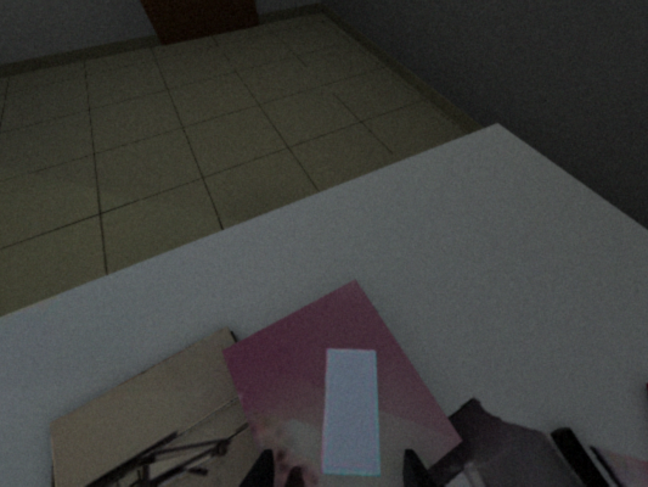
> Camera-to-dark marker at (582, 468) range (centimetres)?
13.5 cm
> Report the depth value at the pink gift box at (289, 420). [centimetres]
12.5 cm
> What depth does the camera see the white paper rectangle at (360, 452) at (centimetres)?
11.6 cm
> What is the distance between the camera and pixel (23, 259) (centimetres)?
118.0 cm
